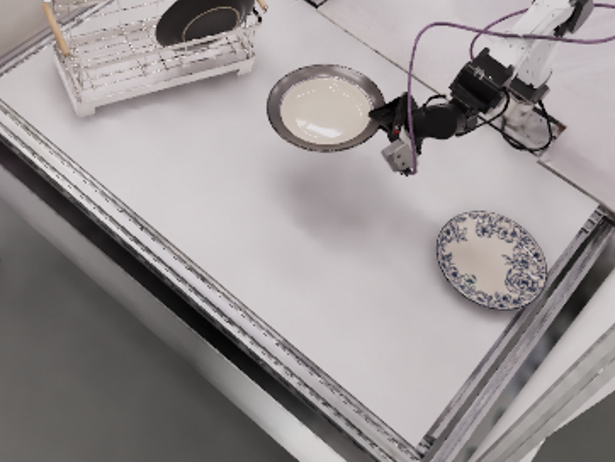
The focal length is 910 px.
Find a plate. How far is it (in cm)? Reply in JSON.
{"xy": [316, 116], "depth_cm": 174.2}
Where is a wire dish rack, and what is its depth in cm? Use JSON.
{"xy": [203, 39], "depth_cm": 186.6}
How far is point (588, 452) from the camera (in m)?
2.379
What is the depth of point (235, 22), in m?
1.904
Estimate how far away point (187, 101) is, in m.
1.963
